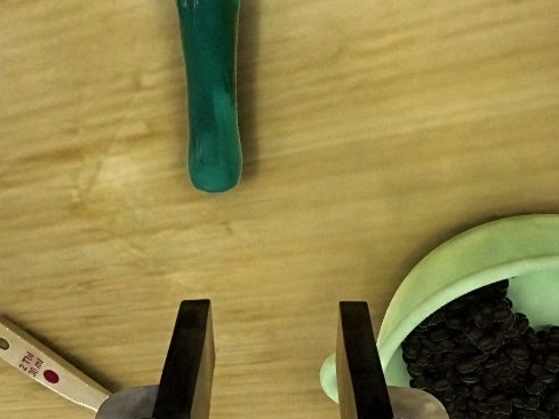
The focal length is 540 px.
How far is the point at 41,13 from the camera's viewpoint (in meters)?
0.24

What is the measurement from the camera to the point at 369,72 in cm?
22.6

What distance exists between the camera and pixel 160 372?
331mm

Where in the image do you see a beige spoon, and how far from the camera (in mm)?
[36, 356], 328 mm

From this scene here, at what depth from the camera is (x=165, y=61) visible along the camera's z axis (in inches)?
9.36

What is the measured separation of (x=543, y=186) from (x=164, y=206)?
17.9 centimetres

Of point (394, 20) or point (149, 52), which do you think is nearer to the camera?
point (394, 20)

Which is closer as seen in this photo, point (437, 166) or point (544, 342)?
point (437, 166)

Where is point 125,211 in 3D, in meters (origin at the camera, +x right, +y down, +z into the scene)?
(-0.080, 0.001, 0.279)

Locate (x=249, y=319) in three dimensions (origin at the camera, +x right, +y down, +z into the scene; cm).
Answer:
(-1.7, 6.2, 30.0)

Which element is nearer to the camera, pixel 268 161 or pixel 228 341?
pixel 268 161

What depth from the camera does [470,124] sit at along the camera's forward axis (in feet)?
0.75

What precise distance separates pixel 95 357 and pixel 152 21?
210 millimetres

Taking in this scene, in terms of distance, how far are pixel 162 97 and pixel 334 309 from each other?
139 millimetres

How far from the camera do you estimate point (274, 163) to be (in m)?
0.25

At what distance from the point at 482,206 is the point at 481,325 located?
0.05 m

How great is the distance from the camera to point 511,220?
9.15 inches

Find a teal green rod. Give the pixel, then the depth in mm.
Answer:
(208,38), 205 mm

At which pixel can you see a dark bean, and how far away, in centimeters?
(552, 352), 25.7 centimeters

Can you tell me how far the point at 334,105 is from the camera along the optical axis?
0.23m
